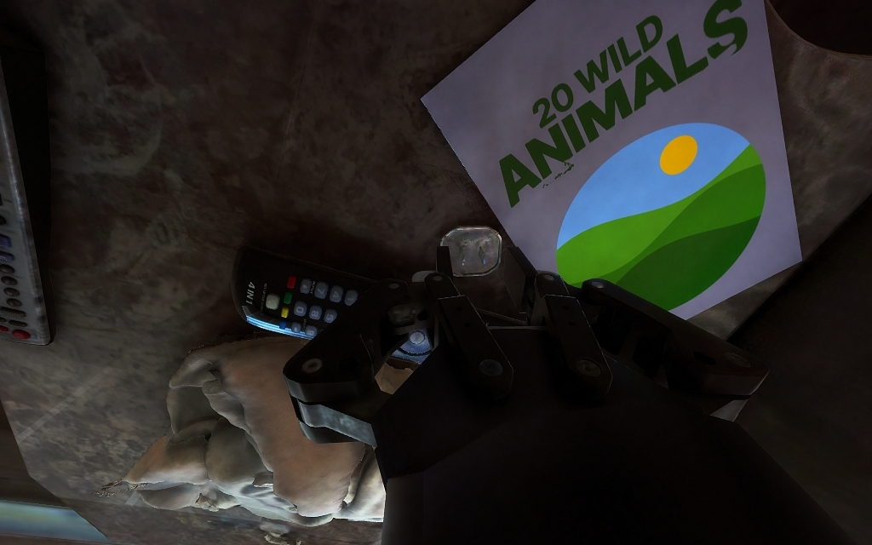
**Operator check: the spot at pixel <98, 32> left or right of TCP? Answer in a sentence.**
Relative to the gripper, the spot at pixel <98, 32> is on the left.

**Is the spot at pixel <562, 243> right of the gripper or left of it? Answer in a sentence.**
The spot at pixel <562, 243> lies to the gripper's right.

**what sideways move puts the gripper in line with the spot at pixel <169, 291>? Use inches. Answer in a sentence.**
The left/right gap between the gripper fingers and the spot at pixel <169, 291> measures 7.9 in to the left.

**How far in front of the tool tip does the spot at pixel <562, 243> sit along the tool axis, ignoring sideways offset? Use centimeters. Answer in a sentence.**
The approach depth from the fingertips to the spot at pixel <562, 243> is about 1.7 cm.

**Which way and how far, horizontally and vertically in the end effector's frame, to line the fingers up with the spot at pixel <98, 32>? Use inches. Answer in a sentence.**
Aligning the claw with the spot at pixel <98, 32> in the gripper's own frame takes 7.1 in to the left and 4.3 in up.

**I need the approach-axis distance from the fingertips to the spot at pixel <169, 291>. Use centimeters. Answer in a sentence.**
Moving straight along its axis, the tool tip reaches the level of the spot at pixel <169, 291> after 2.0 cm.

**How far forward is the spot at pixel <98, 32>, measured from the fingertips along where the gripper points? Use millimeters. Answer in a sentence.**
For the fingertips to be even with the spot at pixel <98, 32>, the arm must advance 22 mm.

